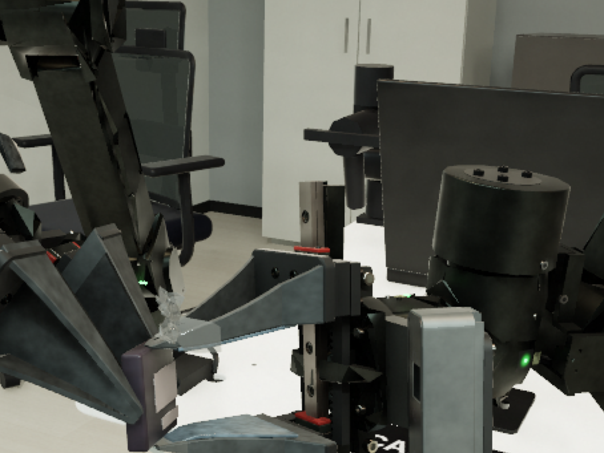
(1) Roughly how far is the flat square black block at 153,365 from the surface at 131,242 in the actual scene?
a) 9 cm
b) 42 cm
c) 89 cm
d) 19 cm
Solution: b
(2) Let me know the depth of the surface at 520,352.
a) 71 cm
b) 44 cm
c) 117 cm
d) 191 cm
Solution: b
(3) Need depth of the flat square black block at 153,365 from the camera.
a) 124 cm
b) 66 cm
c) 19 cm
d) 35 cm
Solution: d
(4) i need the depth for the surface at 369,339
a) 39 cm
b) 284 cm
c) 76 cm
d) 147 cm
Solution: a
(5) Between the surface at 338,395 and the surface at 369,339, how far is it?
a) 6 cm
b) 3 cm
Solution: b
